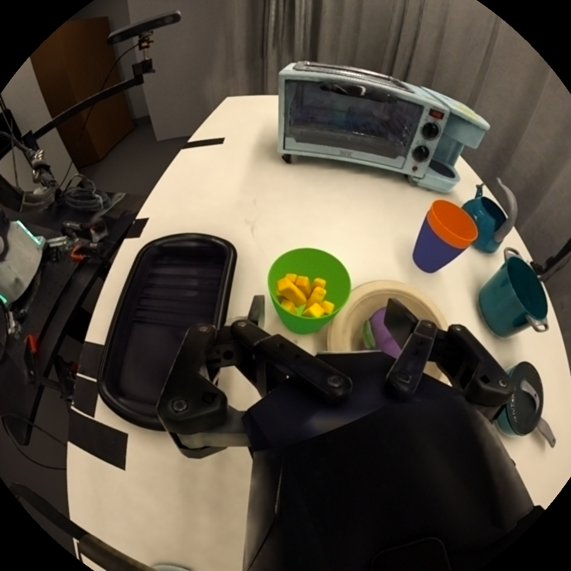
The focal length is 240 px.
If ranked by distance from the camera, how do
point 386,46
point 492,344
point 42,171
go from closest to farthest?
point 42,171
point 492,344
point 386,46

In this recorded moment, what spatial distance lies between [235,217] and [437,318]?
0.328 meters

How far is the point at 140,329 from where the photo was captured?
0.262m

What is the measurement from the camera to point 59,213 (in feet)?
1.438

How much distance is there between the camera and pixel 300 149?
0.419 m

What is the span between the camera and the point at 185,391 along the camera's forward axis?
68 mm

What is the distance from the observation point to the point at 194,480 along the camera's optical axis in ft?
0.585

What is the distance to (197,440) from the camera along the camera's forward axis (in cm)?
6.3

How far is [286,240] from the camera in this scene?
0.346 metres

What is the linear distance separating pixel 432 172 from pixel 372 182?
0.155 meters

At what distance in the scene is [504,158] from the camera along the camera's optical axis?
21.45 inches

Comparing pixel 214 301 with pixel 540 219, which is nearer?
pixel 214 301

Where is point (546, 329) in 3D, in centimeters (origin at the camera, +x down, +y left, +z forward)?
(6.2, -36.6, 18.1)

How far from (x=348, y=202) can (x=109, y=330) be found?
42.0cm

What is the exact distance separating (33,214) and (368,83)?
3.339 ft

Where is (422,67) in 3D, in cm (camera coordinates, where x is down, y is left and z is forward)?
(-116.4, -73.5, 72.3)

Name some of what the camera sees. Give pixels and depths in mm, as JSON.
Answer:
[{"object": "yellow toy fry", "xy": [289, 286], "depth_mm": 206}, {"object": "teal kettle", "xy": [489, 212], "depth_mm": 369}, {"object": "teal pot", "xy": [524, 296], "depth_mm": 261}, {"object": "light blue toaster oven", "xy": [411, 136], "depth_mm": 345}, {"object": "orange cup", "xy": [450, 218], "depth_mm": 287}]

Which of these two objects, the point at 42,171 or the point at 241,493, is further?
the point at 241,493
